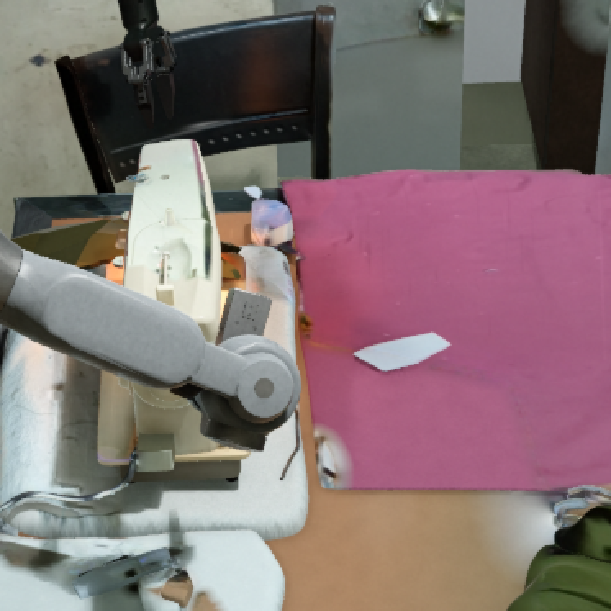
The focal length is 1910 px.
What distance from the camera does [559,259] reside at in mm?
2592

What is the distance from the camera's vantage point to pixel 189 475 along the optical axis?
7.289 ft

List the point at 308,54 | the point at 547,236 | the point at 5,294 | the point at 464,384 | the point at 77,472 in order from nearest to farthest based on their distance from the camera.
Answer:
1. the point at 5,294
2. the point at 77,472
3. the point at 464,384
4. the point at 547,236
5. the point at 308,54

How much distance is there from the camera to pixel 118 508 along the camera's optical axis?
7.221 feet

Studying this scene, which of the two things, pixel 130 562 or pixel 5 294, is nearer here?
pixel 5 294

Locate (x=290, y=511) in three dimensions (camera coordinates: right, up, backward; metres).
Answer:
(-0.017, -0.238, -2.207)

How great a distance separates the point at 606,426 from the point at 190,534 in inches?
21.00

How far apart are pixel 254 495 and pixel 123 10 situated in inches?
27.24

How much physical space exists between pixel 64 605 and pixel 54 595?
0.020m

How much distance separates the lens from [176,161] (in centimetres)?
228.0

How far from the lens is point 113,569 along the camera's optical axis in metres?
2.130

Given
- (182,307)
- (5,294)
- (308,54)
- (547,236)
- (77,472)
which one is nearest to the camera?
(5,294)

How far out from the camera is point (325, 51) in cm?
287.5

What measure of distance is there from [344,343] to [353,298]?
3.58 inches

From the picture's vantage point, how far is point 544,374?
2411 millimetres

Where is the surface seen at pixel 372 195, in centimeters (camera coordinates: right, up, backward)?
(9.5, 15.5, -270.7)

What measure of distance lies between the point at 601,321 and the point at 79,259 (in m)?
0.681

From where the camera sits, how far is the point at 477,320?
2495 mm

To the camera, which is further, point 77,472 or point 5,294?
point 77,472

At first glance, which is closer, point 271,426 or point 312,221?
point 271,426

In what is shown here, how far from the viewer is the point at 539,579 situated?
6.905ft

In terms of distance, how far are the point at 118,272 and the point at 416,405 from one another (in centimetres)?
42.0

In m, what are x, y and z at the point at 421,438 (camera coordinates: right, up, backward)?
(0.141, -0.161, -2.323)
